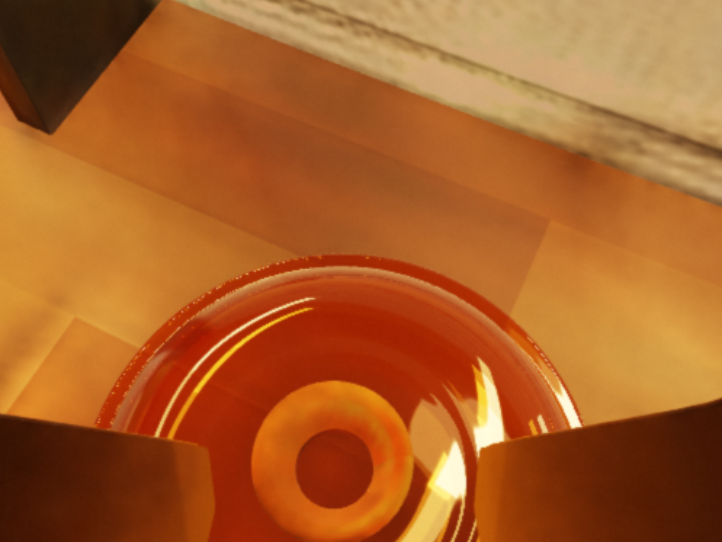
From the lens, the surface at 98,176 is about 5.9 inches away.
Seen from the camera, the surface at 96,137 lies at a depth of 6.0 inches.
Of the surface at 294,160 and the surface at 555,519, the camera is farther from the surface at 294,160.
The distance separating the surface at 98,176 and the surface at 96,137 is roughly 0.4 inches.
